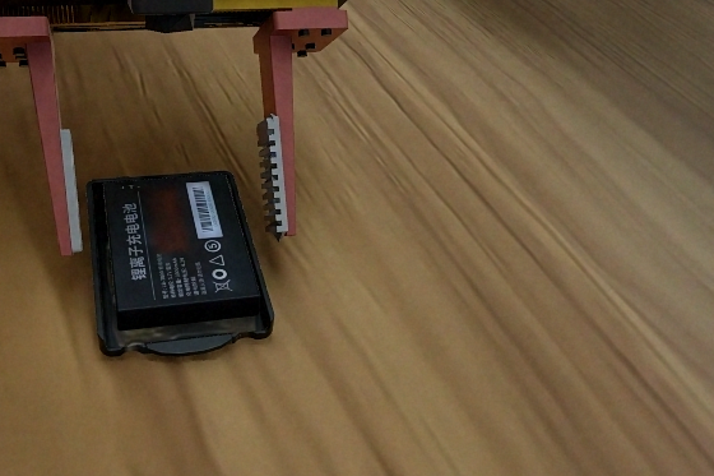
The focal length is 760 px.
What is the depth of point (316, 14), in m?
0.26
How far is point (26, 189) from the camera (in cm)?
31.1
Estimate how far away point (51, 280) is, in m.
0.28
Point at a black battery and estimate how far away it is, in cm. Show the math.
Pixel: (172, 273)
Edge pixels: (110, 257), (246, 243)
Apparent size = √((246 - 110)² + (257 - 243)²) = 137 px
True size ≈ 4.9 cm
Distance = focal length · true size / apparent size = 760 · 4.9 / 137 = 27.2 cm
